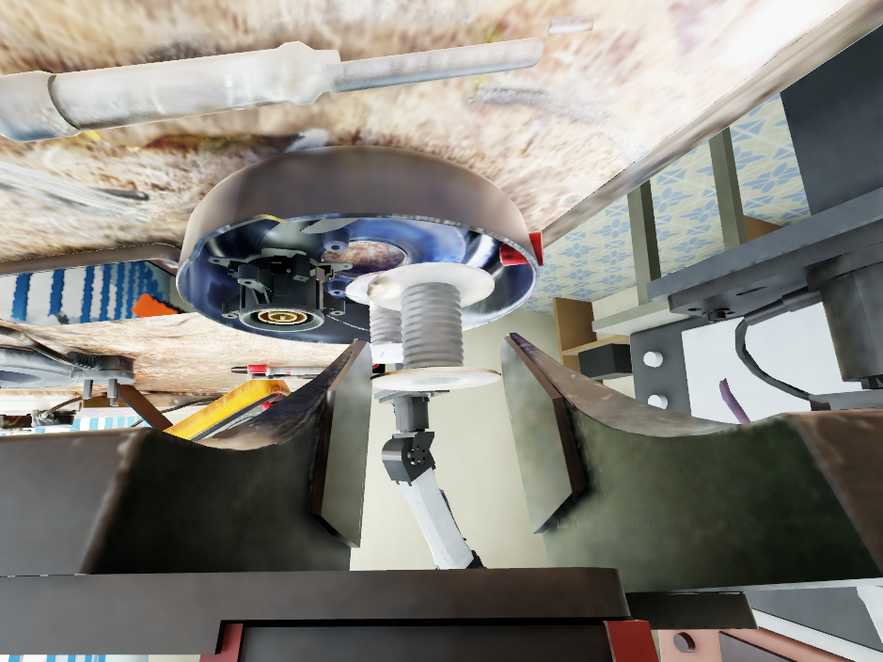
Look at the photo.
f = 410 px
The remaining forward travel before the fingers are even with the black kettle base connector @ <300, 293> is 34 mm.
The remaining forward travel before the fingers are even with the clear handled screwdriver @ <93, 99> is 16 mm.
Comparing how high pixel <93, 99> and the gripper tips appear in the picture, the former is higher.
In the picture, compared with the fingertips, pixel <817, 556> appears lower.
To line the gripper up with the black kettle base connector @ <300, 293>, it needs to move 54 mm left.
